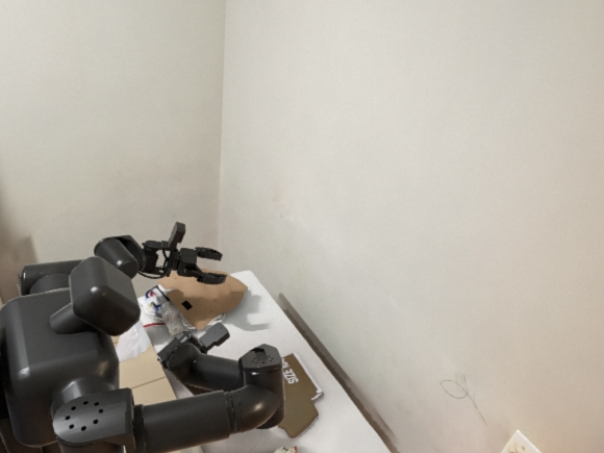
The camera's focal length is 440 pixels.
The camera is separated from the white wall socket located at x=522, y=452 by 3.5 ft.
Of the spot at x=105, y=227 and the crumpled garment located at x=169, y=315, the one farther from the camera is the spot at x=105, y=227.
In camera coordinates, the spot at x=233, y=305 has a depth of 5.3 ft.
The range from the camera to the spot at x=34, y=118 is 6.4 ft.
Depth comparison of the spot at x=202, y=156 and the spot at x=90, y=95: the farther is the spot at x=202, y=156.
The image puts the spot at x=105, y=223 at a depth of 7.7 ft.
